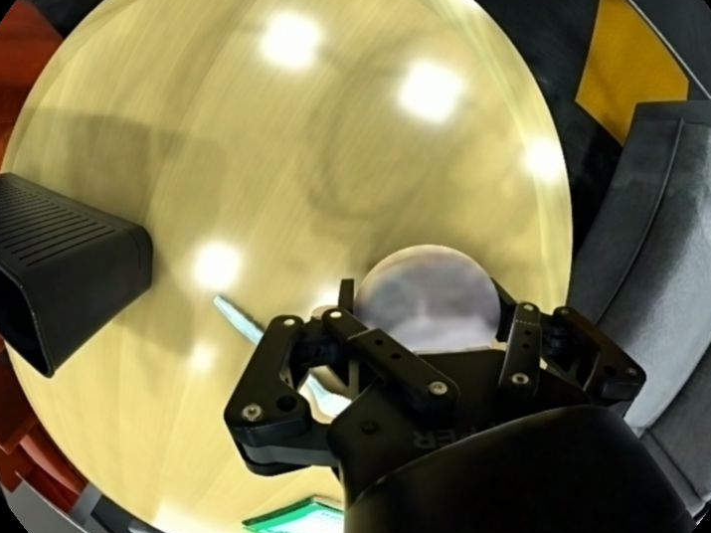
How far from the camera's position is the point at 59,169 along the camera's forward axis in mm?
155

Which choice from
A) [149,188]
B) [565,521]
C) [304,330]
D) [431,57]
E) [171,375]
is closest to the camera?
[565,521]

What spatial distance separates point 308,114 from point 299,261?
89mm

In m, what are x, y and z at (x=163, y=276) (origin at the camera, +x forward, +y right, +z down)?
(0.189, -0.143, 0.009)

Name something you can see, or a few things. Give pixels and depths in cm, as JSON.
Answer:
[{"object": "black utensil holder", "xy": [49, 281], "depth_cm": 8.7}]

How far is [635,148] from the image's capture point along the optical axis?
439 millimetres

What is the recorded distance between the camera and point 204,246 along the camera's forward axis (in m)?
0.180

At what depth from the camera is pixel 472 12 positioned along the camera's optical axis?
0.410 feet

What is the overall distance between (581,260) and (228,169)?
72.6cm

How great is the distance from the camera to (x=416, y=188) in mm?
167

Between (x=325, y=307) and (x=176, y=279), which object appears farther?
(x=176, y=279)

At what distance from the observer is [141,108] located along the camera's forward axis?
0.145 m

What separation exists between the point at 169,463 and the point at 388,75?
19.57 inches

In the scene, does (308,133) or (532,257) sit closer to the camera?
(308,133)

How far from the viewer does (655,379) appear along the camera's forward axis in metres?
0.409

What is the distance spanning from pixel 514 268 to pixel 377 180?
0.112 metres

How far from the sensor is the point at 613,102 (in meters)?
0.579

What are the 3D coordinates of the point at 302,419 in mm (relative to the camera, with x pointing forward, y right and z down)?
(70, -14, 40)
